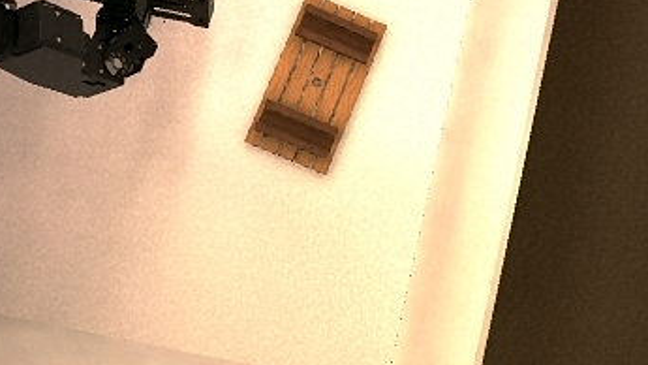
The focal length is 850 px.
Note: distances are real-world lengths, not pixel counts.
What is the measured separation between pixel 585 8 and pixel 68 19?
4.334 ft

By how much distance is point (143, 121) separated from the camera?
99.6cm

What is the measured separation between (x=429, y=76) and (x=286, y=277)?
28.9 centimetres

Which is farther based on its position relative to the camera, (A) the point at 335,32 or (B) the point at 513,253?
(B) the point at 513,253

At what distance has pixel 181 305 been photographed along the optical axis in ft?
3.211

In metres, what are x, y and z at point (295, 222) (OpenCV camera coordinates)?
(-0.031, 0.047, 0.987)

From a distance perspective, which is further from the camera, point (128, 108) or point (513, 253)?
point (513, 253)

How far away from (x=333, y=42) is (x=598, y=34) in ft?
3.200

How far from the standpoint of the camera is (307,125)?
0.988 m

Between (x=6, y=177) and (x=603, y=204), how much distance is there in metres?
1.196

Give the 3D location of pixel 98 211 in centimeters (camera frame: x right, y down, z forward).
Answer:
(-25.0, 3.3, 98.7)

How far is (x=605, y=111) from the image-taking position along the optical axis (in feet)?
5.739

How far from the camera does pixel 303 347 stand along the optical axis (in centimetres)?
97.5

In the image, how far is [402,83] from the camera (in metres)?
1.001

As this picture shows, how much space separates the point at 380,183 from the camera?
3.252 feet

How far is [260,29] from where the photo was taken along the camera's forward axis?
1.005 meters

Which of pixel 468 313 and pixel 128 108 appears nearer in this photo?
pixel 468 313
